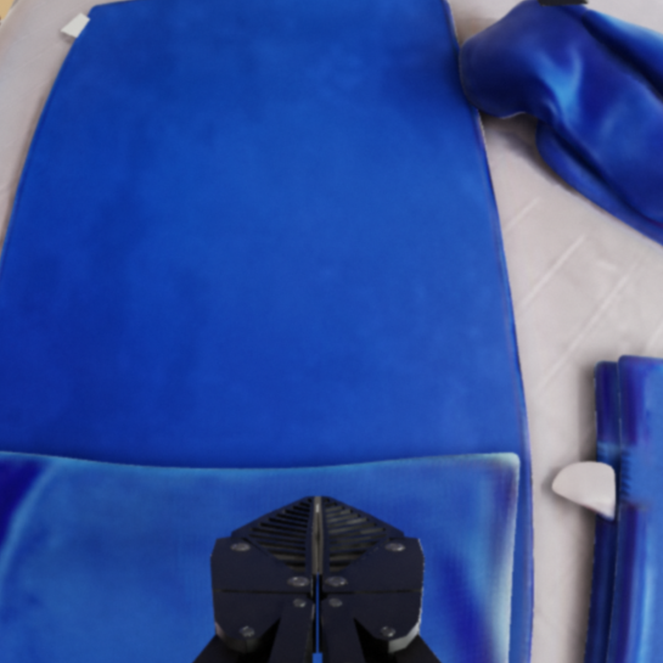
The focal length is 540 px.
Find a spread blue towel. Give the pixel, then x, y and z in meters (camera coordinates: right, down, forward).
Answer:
[201,196], at (-0.073, -0.077, 0.298)

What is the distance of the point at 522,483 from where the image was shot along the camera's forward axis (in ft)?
0.797

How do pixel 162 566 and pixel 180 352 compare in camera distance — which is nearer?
pixel 162 566

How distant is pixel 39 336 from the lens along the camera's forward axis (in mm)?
266

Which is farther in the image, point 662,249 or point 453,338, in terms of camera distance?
point 662,249

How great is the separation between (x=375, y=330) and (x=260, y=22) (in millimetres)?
256

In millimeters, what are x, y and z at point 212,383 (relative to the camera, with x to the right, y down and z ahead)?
(-57, 25, 255)

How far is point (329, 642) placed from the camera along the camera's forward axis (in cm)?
9.3

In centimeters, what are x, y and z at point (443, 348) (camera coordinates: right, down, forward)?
(5.6, 0.8, 26.7)

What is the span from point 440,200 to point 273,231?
3.80 inches

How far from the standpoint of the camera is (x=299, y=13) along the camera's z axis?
14.20 inches

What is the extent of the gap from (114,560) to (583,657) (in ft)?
0.758

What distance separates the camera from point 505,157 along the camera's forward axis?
0.319 metres

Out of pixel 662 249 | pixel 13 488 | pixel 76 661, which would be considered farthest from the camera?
pixel 662 249

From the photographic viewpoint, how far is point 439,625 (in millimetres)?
211

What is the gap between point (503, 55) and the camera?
307 mm

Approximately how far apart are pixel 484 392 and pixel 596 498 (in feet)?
0.254

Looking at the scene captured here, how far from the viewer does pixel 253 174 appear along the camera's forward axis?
30.4cm
